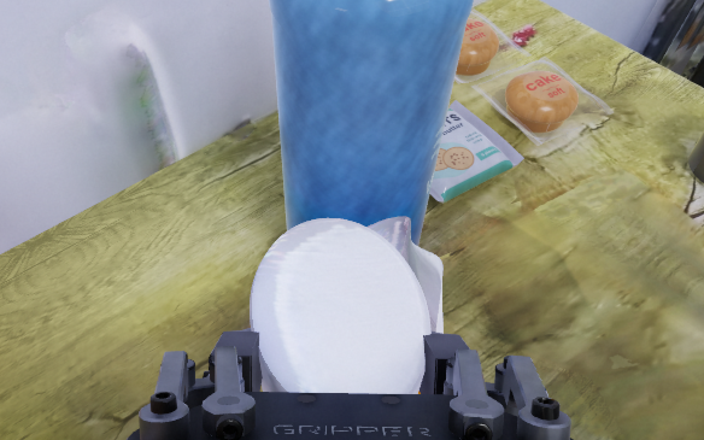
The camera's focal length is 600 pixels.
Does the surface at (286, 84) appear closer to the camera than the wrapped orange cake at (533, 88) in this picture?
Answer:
yes
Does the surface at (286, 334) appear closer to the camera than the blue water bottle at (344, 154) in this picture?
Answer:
yes
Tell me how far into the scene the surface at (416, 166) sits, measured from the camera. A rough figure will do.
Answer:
Roughly 37 centimetres.
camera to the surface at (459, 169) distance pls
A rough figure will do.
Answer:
52 centimetres, roughly.
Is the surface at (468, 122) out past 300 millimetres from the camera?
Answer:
yes
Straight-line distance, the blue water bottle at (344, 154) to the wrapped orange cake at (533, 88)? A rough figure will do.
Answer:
They're about 29 centimetres apart.
